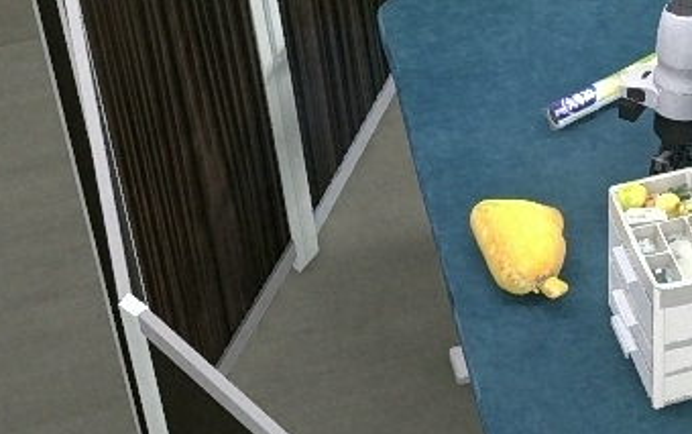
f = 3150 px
The distance from the camera to the white drawer organizer at (660, 337) is 4.34 m.
The distance from the camera to the yellow plush toy at (524, 227) is 4.58 m.
The distance from the camera to point (369, 9) is 5.70 m.
The distance from the camera to point (505, 137) is 4.82 m.
The distance from the camera to point (241, 125) is 5.26 m.
The distance from the camera to point (328, 111) is 5.61 m.
Point (119, 278) has a depth from the camera of 3.35 m.
The depth at point (169, 355) is 3.30 m.
